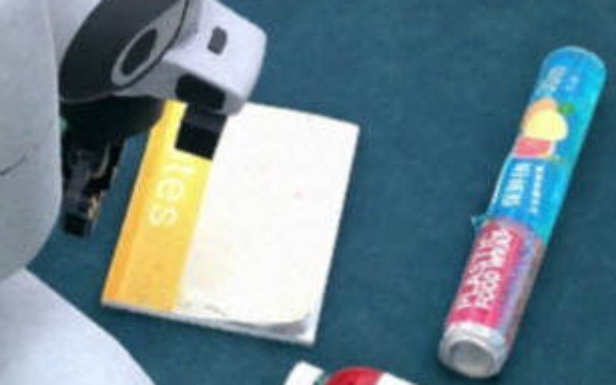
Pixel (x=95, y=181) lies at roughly 5.6 feet from the camera.
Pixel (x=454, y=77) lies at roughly 6.5 feet from the camera.
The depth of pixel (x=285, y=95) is 6.4 feet.
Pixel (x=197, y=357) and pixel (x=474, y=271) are 0.6 feet apart.
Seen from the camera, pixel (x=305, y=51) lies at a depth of 6.5 feet.
